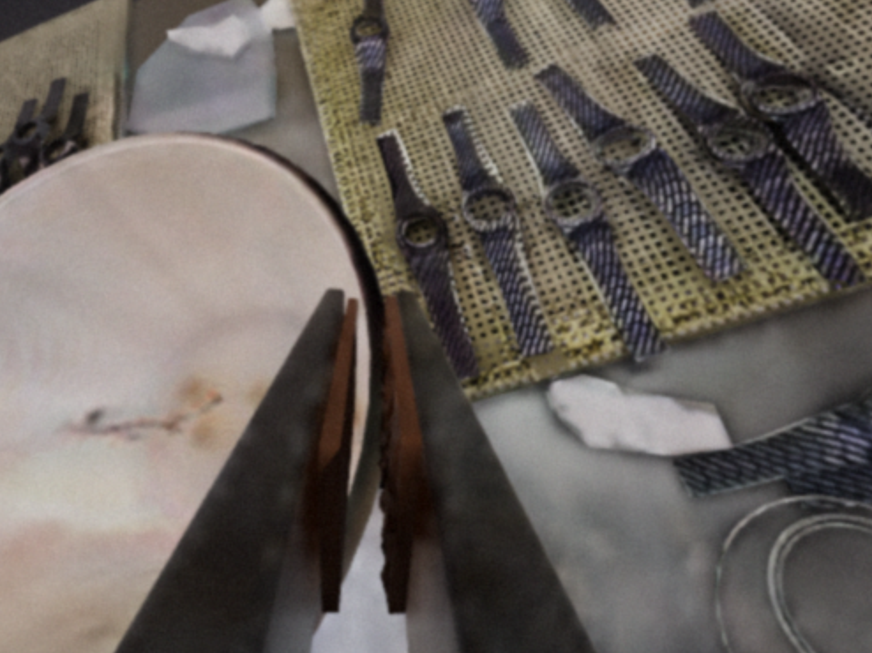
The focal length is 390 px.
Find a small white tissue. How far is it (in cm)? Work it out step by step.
Location: (648, 431)
Edge pixels: (631, 451), (645, 393)
Size in pixels = sqrt((645 - 631)**2 + (451 - 393)**2) = 60 px
Actual size ~ 3.4 cm
Depth = focal length * actual size / size in pixels = 390 * 3.4 / 60 = 22.1 cm
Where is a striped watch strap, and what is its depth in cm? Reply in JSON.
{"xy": [722, 41], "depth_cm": 28.8}
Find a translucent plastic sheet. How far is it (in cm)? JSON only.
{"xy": [186, 90], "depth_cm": 41.7}
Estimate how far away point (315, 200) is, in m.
0.091
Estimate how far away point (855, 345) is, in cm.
21.7
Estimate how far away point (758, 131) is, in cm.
25.3
